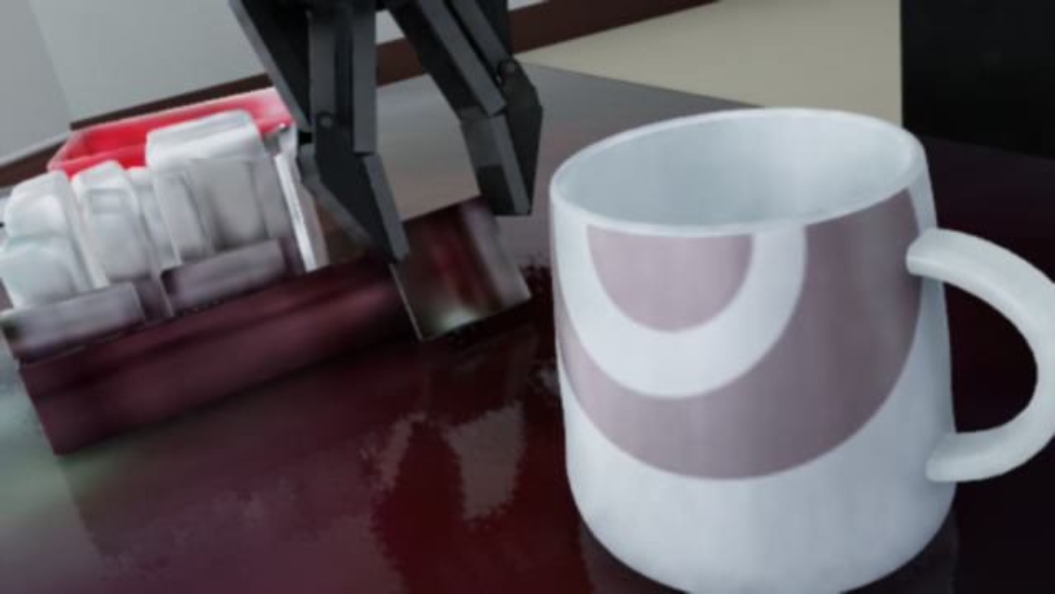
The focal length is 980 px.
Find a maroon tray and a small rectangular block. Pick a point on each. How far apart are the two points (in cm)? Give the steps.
Maroon tray: at (135, 372), depth ≈ 34.3 cm
Small rectangular block: at (467, 286), depth ≈ 36.9 cm
Difference across the image ≈ 11.8 cm
Depth difference = 36.9 - 34.3 = 2.6 cm
Distance = sqrt(difference across the image^2 + depth difference^2) = sqrt(11.8^2 + 2.6^2) = 12.1 cm
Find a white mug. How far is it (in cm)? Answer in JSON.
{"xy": [737, 378], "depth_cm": 19.8}
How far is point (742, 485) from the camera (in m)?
0.207
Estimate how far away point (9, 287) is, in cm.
34.0
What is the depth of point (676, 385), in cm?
20.4
